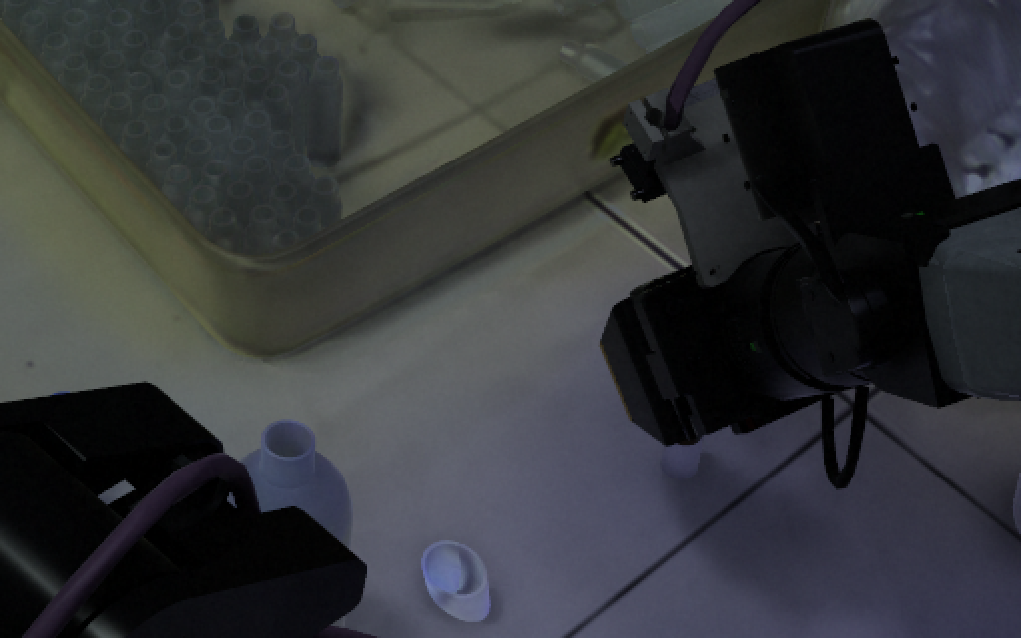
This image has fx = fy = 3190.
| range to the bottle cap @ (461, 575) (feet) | 4.3 |
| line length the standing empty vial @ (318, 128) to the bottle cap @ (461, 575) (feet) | 0.8 |
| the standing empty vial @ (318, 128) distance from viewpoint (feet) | 4.7 |
